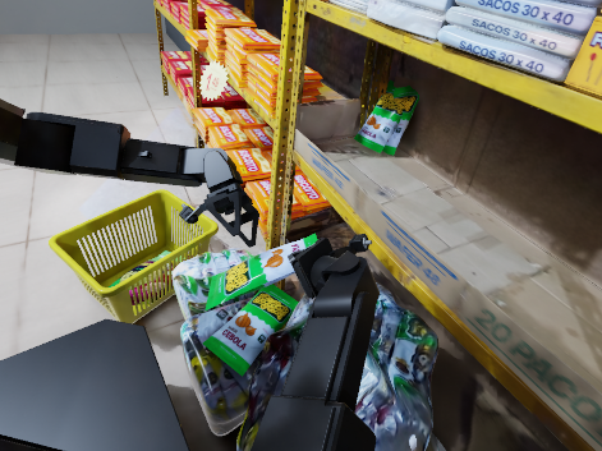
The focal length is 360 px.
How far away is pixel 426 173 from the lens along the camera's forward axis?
88.7cm

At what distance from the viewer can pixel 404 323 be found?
753 millimetres

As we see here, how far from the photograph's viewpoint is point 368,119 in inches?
38.27

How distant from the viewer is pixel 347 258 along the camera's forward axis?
55.0 centimetres

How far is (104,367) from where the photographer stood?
0.792 meters

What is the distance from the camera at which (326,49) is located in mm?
1253

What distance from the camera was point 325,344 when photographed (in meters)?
0.447

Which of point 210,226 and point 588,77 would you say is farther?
point 210,226

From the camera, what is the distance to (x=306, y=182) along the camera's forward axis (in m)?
1.316

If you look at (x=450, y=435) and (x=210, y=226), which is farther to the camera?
(x=210, y=226)

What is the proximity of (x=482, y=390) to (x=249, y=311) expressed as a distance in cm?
56.0

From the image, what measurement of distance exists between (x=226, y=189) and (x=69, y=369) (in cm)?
45.8

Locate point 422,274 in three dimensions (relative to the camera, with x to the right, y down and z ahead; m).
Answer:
(0.214, 0.080, 0.611)

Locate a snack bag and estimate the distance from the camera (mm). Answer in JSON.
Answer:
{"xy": [254, 276], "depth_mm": 684}

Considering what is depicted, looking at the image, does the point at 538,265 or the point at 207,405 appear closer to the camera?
the point at 538,265

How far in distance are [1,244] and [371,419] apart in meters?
1.362

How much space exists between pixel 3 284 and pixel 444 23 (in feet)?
4.674

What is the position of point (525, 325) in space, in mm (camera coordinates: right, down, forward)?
(354, 153, 541)
